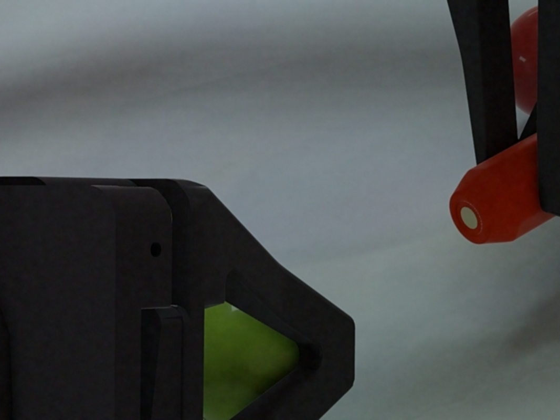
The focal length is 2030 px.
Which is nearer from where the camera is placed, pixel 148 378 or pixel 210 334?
pixel 148 378

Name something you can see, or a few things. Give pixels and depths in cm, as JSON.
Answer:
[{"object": "red stick", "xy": [505, 213], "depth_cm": 44.5}]

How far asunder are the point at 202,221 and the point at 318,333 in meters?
0.060

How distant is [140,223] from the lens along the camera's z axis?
0.316 metres

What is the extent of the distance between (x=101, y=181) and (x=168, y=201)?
0.012 m

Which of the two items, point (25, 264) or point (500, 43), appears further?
point (500, 43)

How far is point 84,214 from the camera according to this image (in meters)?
0.316

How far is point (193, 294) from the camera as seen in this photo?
1.120 feet

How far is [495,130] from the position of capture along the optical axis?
1.518 ft

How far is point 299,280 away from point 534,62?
193mm

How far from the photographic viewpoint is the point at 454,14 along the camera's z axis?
1.522 feet

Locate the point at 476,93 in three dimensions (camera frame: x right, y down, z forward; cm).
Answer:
(4.5, -2.7, 46.2)

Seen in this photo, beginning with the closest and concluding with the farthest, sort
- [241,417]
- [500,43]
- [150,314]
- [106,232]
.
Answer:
1. [106,232]
2. [150,314]
3. [241,417]
4. [500,43]

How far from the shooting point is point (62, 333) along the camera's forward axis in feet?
1.047

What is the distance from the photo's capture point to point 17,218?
326 millimetres

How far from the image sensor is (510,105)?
1.525 ft

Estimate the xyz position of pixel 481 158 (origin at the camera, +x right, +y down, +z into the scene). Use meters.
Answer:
(0.046, -0.012, 0.464)
